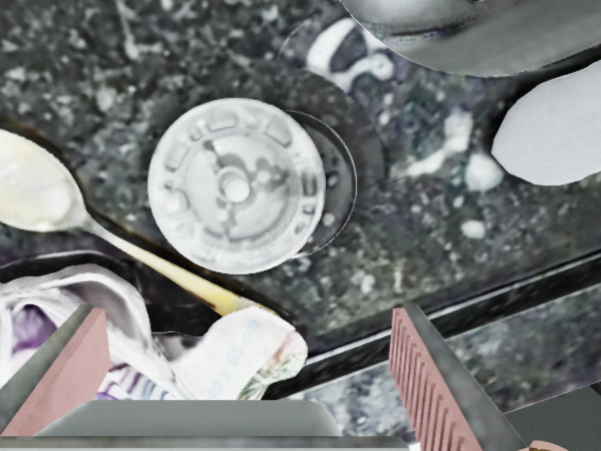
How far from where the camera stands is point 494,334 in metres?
0.233

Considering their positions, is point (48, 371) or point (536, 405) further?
point (536, 405)

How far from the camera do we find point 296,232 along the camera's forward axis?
8.62 inches

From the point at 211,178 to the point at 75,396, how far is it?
11.7cm

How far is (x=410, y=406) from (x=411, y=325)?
0.020m

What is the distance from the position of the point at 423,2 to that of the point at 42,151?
0.899ft

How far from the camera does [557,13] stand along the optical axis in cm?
34.6

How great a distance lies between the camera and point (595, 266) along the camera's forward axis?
244mm

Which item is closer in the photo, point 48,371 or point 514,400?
point 48,371

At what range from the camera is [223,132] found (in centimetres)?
21.1

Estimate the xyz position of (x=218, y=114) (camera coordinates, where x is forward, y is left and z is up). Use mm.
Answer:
(205, 34, 46)

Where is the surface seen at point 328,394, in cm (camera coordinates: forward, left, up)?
(23.6, -1.3, -8.0)

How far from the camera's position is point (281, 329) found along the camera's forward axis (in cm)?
23.8

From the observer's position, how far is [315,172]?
214 millimetres

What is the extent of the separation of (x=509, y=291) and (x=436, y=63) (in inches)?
6.87

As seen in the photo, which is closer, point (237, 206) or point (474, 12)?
point (237, 206)

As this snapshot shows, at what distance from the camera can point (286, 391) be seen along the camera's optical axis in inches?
9.47
